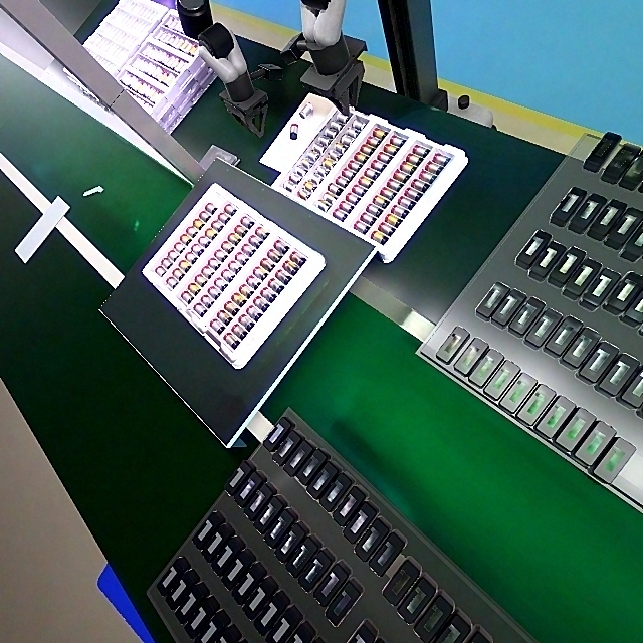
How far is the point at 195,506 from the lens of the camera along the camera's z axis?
0.777 meters

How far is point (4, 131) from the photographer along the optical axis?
4.869ft

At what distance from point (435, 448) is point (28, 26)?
3.049ft

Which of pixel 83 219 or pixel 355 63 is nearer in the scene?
pixel 355 63

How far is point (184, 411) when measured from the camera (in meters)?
0.849

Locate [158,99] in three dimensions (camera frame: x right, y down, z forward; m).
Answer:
(-0.453, -0.615, 1.091)

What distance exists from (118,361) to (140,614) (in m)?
0.528

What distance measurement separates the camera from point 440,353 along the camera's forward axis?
67.0 centimetres

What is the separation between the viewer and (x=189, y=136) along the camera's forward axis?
1.105 metres

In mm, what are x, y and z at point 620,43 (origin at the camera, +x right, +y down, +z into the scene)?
(1162, -1080, 1527)

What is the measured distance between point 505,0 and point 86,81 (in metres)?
1.935

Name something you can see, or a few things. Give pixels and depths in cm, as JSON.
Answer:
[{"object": "dark green platform", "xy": [167, 330], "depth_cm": 83.9}, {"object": "white tray", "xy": [430, 195], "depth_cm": 77.0}, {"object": "grey metal post", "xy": [175, 154], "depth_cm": 88.9}]

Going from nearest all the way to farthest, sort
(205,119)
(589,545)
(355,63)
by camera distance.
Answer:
(589,545) < (355,63) < (205,119)

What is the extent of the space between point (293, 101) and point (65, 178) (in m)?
0.797

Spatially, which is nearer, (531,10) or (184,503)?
(184,503)

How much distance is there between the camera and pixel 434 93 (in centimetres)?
140.7

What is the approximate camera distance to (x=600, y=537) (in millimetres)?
556

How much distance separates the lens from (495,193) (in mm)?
750
